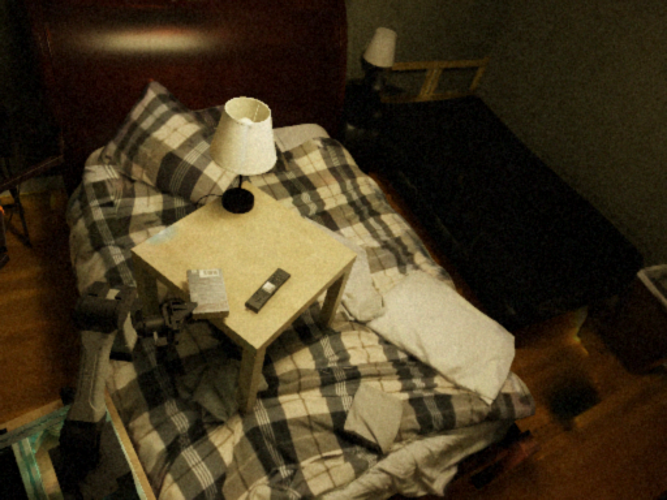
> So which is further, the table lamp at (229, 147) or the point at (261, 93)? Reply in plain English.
Checking the table lamp at (229, 147) against the point at (261, 93), the farther from the camera turns out to be the point at (261, 93).
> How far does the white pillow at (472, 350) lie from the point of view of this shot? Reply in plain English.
The camera sees the white pillow at (472, 350) at a depth of 197 centimeters.
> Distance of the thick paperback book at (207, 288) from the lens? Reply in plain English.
In camera coordinates, the thick paperback book at (207, 288) has a depth of 145 centimeters.
